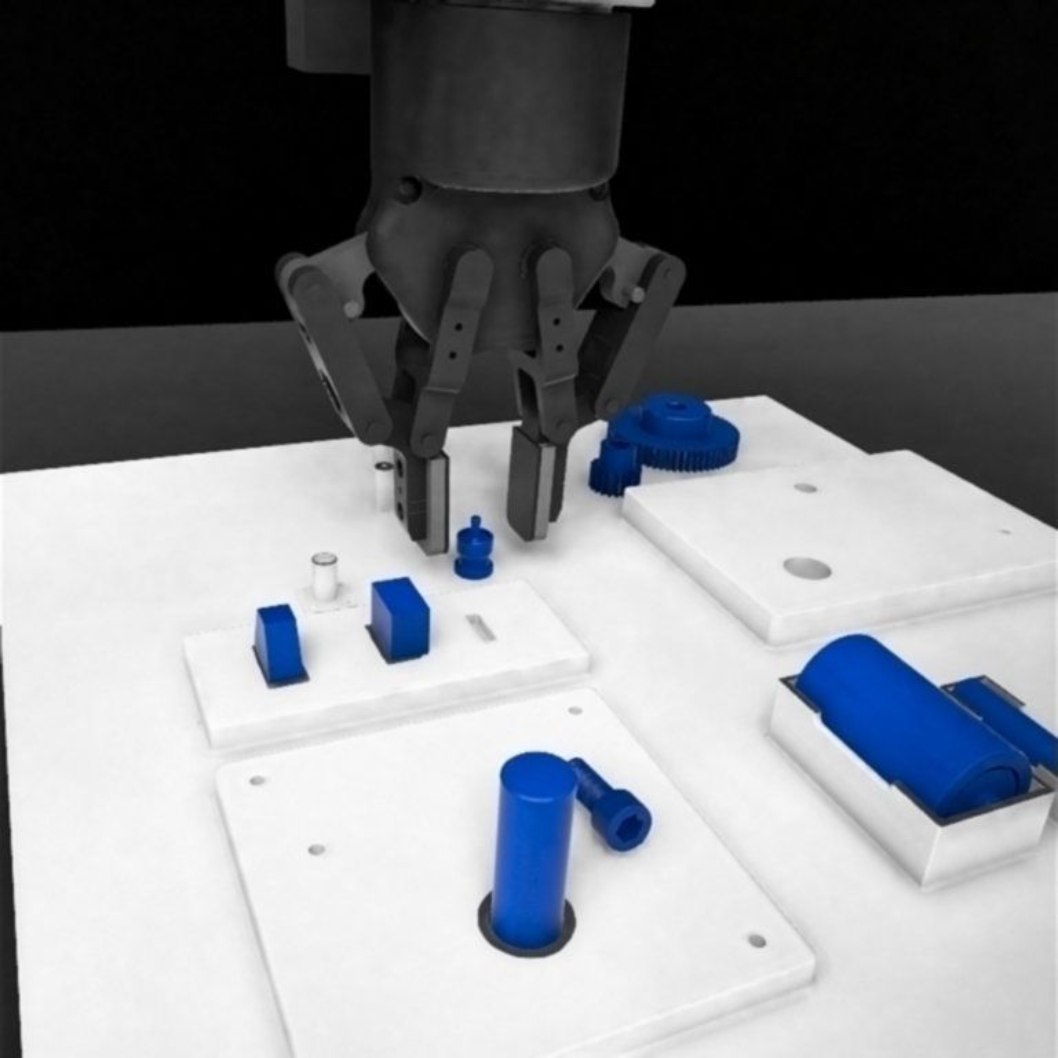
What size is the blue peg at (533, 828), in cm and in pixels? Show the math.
Actual size ≈ 4.4 cm
Endpoints: (523, 949), (541, 752)
Apparent size = √((541 − 523)² + (949 − 752)²) = 198 px
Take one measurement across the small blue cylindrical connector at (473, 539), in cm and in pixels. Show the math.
Actual size ≈ 2.4 cm
Endpoints: (473, 515), (473, 579)
Apparent size = 579 − 515 = 64 px
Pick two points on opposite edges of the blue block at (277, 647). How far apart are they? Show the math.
Actual size ≈ 2.2 cm
Endpoints: (271, 606), (282, 680)
Apparent size = √((282 − 271)² + (680 − 606)²) = 75 px
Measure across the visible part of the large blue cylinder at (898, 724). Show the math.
Actual size ≈ 6.1 cm
Endpoints: (811, 657), (998, 801)
Apparent size = √((998 − 811)² + (801 − 657)²) = 236 px
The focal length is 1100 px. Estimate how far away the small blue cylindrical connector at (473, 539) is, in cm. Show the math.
Distance from the camera = focal length × actual size ÷ apparent size = 1100 × 2.4 ÷ 64 = 41.2 cm
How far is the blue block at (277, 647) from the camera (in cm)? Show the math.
Distance from the camera = focal length × actual size ÷ apparent size = 1100 × 2.2 ÷ 75 = 32.3 cm
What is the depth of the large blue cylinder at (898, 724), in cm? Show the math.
Distance from the camera = focal length × actual size ÷ apparent size = 1100 × 6.1 ÷ 236 = 28.4 cm
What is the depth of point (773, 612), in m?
0.36
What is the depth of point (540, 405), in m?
0.37
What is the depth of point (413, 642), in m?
0.33
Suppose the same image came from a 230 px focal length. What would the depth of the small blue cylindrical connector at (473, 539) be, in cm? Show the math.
Distance from the camera = focal length × actual size ÷ apparent size = 230 × 2.4 ÷ 64 = 8.6 cm
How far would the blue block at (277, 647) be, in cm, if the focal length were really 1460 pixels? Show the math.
Distance from the camera = focal length × actual size ÷ apparent size = 1460 × 2.2 ÷ 75 = 42.8 cm
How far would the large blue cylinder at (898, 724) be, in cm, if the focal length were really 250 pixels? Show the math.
Distance from the camera = focal length × actual size ÷ apparent size = 250 × 6.1 ÷ 236 = 6.5 cm
